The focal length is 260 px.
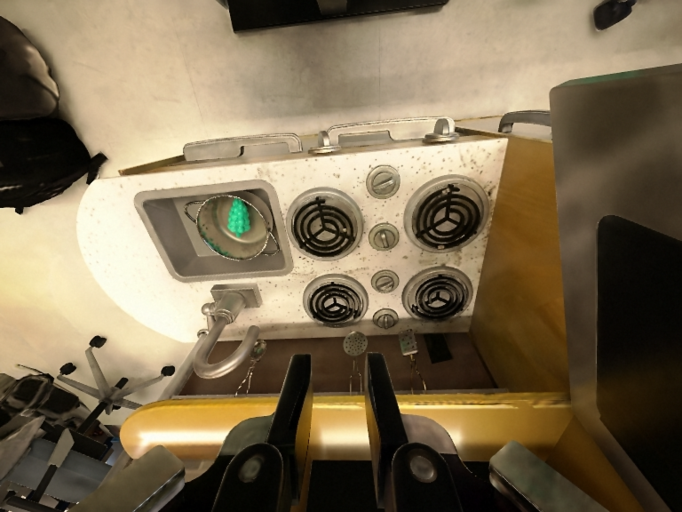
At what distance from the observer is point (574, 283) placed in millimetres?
176

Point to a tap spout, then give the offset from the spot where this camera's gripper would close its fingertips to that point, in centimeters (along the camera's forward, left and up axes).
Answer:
[222, 366], offset (25.4, 16.3, -10.7)

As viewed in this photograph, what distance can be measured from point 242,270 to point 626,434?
1.709 feet

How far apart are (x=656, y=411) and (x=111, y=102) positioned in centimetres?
135.0

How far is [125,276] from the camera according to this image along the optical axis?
520 millimetres

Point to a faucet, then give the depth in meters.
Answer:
(235, 302), 0.483 meters

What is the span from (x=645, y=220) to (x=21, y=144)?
1.370m

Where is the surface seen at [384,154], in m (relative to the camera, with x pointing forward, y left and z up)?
(0.383, -0.065, 0.153)

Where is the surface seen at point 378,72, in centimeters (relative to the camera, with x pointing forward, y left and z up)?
(79.6, -11.8, 57.1)

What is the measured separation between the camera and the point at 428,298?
492 mm

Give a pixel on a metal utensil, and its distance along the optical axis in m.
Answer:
(358,340), 0.481 m

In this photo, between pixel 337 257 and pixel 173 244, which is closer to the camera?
pixel 337 257

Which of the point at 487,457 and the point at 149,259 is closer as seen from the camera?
the point at 487,457

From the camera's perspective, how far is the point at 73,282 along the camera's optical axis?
1270 millimetres

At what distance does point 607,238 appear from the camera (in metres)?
0.133

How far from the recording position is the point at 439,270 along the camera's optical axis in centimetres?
46.9

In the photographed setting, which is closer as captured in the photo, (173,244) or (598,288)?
(598,288)

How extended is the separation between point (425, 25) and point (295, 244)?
775 millimetres

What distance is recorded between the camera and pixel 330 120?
86.7 centimetres

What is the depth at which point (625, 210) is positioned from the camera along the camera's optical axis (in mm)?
115
